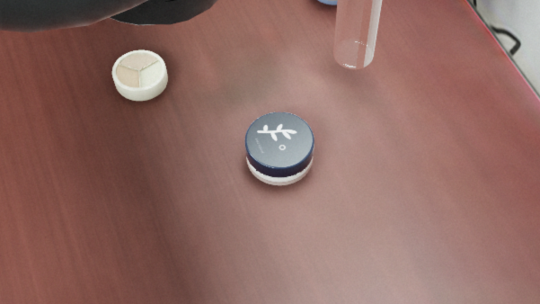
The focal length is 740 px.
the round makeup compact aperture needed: 1.8 in
